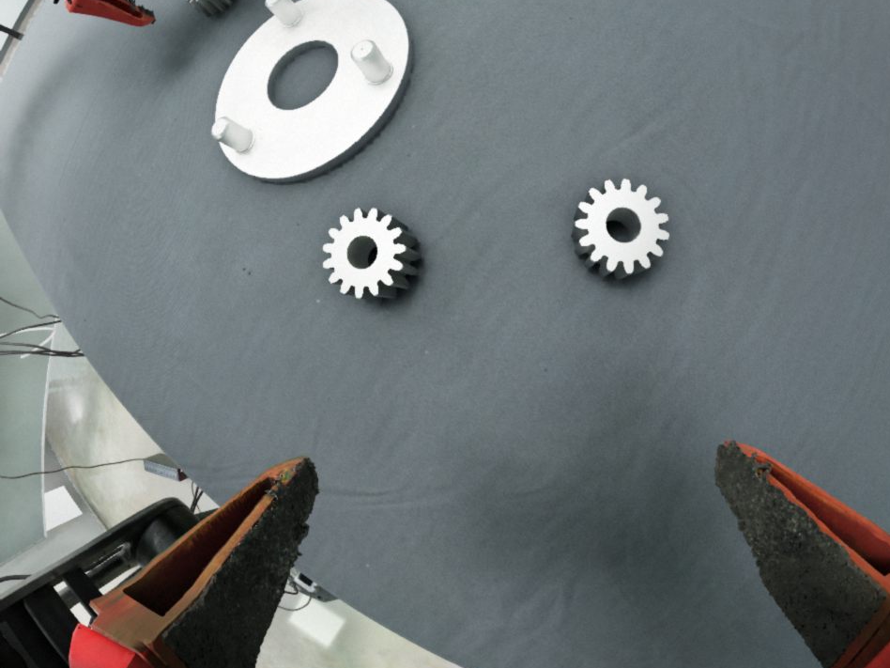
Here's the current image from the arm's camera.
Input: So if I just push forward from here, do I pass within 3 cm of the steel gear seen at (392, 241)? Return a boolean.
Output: False
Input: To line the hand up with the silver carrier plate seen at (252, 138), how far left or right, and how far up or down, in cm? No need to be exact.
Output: Left by 15 cm, up by 11 cm
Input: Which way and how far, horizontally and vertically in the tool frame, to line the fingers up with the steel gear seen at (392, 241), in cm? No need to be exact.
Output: Left by 5 cm, up by 5 cm
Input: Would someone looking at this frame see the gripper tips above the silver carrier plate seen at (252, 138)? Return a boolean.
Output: False
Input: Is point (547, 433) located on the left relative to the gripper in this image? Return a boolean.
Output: False
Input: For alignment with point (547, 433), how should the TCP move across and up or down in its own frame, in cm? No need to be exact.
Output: Right by 2 cm, down by 5 cm
